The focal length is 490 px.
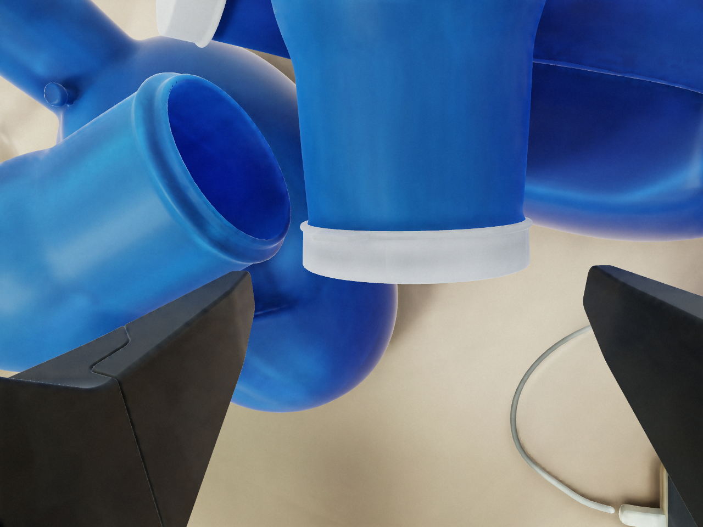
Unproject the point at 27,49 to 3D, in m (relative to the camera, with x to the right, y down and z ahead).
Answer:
(-0.131, -0.086, 0.196)

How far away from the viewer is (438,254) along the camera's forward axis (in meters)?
0.104

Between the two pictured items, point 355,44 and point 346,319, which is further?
point 346,319

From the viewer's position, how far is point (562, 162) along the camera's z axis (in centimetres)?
18.3

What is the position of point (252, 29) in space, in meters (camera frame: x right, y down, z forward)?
(-0.034, -0.080, 0.167)

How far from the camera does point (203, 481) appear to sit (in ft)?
1.228

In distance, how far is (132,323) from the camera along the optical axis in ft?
0.264

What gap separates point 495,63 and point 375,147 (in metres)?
0.030

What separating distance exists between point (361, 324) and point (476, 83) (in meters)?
0.156

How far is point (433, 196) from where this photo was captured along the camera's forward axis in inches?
4.07

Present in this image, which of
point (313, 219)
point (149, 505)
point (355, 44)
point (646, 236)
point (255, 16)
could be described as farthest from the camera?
point (646, 236)

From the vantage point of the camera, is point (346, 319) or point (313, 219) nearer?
point (313, 219)

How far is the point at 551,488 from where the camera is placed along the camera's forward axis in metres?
0.297

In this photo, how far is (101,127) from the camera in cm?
12.2

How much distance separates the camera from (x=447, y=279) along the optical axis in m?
0.105

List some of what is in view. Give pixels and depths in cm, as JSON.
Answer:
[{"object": "charging cable", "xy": [585, 503], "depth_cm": 28.9}, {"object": "large cap", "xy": [490, 250], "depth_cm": 10.7}]

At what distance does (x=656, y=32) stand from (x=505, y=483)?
10.43 inches

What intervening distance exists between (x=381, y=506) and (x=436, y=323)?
0.450 feet
